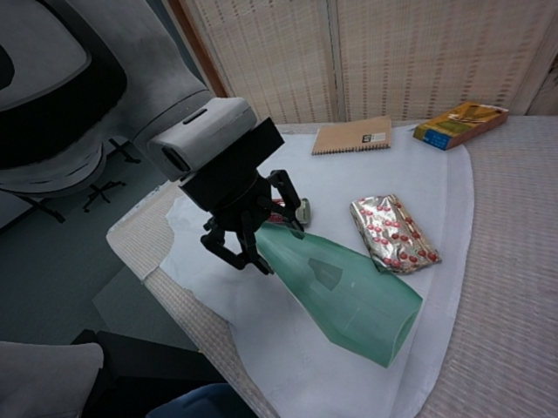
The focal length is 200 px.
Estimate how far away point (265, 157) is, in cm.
16.5
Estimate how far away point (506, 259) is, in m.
0.273
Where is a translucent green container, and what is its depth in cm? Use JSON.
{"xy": [377, 323], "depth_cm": 16.0}
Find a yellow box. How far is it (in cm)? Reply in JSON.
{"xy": [441, 131], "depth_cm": 43.4}
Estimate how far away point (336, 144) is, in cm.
56.8
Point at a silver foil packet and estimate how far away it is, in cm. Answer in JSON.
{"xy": [390, 234], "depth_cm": 33.1}
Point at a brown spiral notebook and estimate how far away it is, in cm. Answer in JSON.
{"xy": [338, 141], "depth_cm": 57.3}
